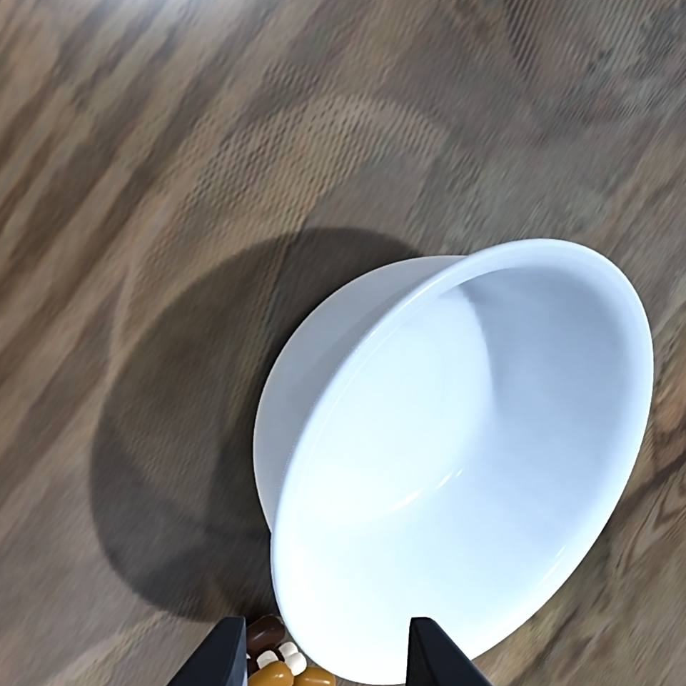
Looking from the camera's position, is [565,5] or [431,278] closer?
[431,278]

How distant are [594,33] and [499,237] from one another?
64 mm

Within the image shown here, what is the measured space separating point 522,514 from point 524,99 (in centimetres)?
12.0

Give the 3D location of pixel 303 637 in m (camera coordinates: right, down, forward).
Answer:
(-0.009, 0.065, 0.185)

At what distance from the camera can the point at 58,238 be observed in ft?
0.579

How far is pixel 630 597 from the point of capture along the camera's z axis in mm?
382

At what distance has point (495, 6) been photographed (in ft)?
0.716

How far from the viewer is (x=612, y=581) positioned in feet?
1.202

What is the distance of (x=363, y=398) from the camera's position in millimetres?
233

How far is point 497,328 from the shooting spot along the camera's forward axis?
0.245 meters

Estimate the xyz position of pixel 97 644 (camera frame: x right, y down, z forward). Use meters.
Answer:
(-0.064, 0.079, 0.221)

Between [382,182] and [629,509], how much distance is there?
0.207 metres

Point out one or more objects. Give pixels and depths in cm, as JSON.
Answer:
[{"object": "white bowl", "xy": [372, 470], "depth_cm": 24.5}]

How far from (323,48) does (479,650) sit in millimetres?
161

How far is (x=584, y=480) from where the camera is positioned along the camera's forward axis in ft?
0.791

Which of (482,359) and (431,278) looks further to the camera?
(482,359)

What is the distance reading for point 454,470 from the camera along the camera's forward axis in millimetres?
259

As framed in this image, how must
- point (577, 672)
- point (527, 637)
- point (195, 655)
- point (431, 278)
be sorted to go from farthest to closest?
point (577, 672)
point (527, 637)
point (431, 278)
point (195, 655)
